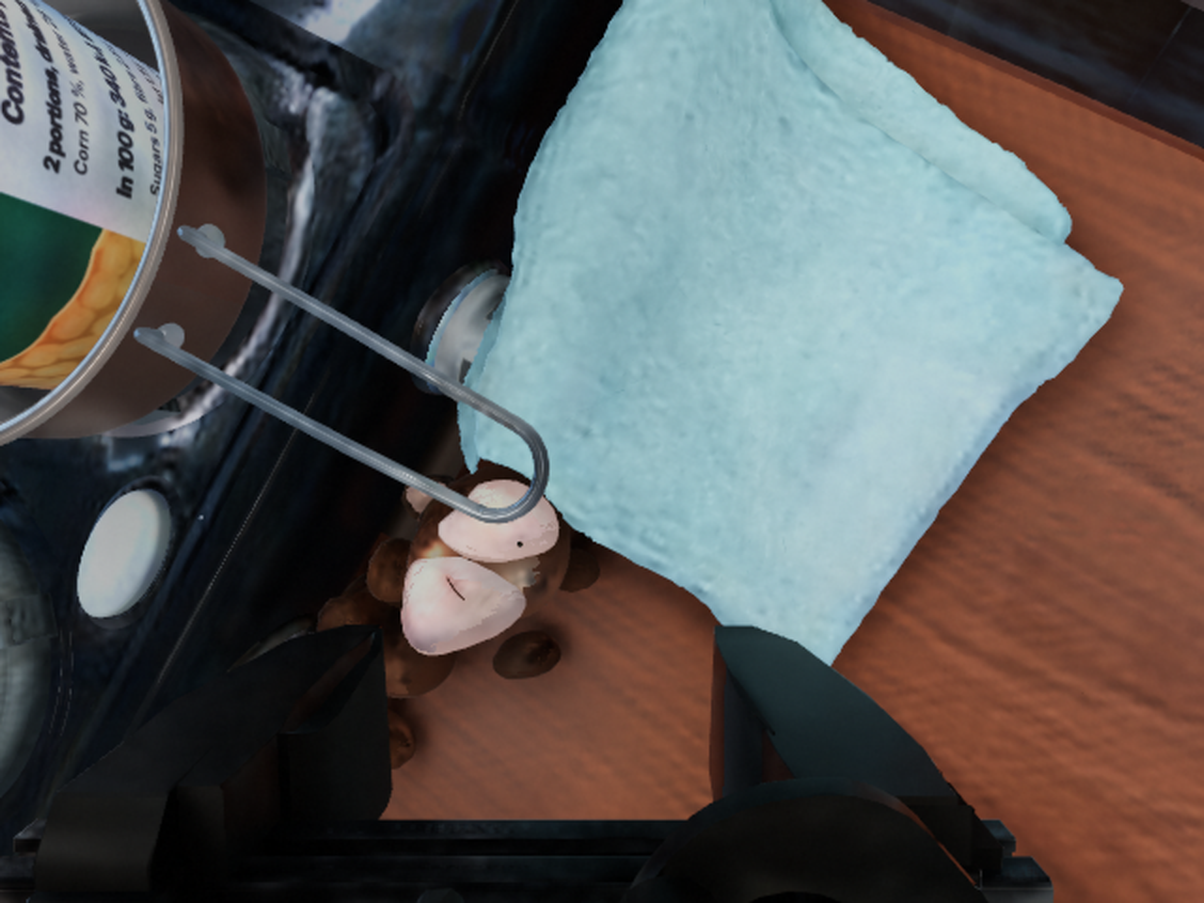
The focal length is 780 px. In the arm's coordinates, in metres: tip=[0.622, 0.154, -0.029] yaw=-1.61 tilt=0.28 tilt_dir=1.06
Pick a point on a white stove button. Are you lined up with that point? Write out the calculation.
White stove button: at (123, 546)
Spot straight below the gripper: (639, 619)
Gap right in the image ≈ -0.100 m
Gap up in the image ≈ 0.019 m
Image right, in the arm's axes = (cos(yaw), sin(yaw)) = (cos(-1.61), sin(-1.61)) = (-0.039, -0.999)
Image up, in the arm's axes = (-sin(yaw), cos(yaw)) = (0.999, -0.039)
Move = gap right · image right + gap up · image up = -0.100 · (-0.039, -0.999) + 0.019 · (0.999, -0.039) = (0.023, 0.099) m
New position = tip + move = (0.622, 0.154) + (0.023, 0.099) = (0.645, 0.253) m
Length of the move = √(0.023² + 0.099²) = 0.102 m
Lined up (within 0.02 m)? 0.102 ≥ 0.02, so no
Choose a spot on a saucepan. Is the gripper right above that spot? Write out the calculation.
Saucepan: at (222, 162)
Spot straight below the gripper: (639, 619)
Gap right in the image ≈ -0.056 m
Gap up in the image ≈ 0.087 m
Image right, in the arm's axes = (cos(yaw), sin(yaw)) = (cos(-1.61), sin(-1.61)) = (-0.039, -0.999)
Image up, in the arm's axes = (-sin(yaw), cos(yaw)) = (0.999, -0.039)
Move = gap right · image right + gap up · image up = -0.056 · (-0.039, -0.999) + 0.087 · (0.999, -0.039) = (0.089, 0.053) m
New position = tip + move = (0.622, 0.154) + (0.089, 0.053) = (0.711, 0.207) m
Length of the move = √(0.089² + 0.053²) = 0.104 m
Lined up (within 0.02 m)? 0.104 ≥ 0.02, so no
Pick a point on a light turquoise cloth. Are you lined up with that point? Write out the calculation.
Light turquoise cloth: at (683, 254)
Spot straight below the gripper: (639, 619)
Gap right in the image ≈ 0.015 m
Gap up in the image ≈ 0.077 m
Image right, in the arm's axes = (cos(yaw), sin(yaw)) = (cos(-1.61), sin(-1.61)) = (-0.039, -0.999)
Image up, in the arm's axes = (-sin(yaw), cos(yaw)) = (0.999, -0.039)
Move = gap right · image right + gap up · image up = 0.015 · (-0.039, -0.999) + 0.077 · (0.999, -0.039) = (0.076, -0.018) m
New position = tip + move = (0.622, 0.154) + (0.076, -0.018) = (0.698, 0.136) m
Length of the move = √(0.076² + (-0.018)²) = 0.078 m
Lined up (within 0.02 m)? 0.078 ≥ 0.02, so no
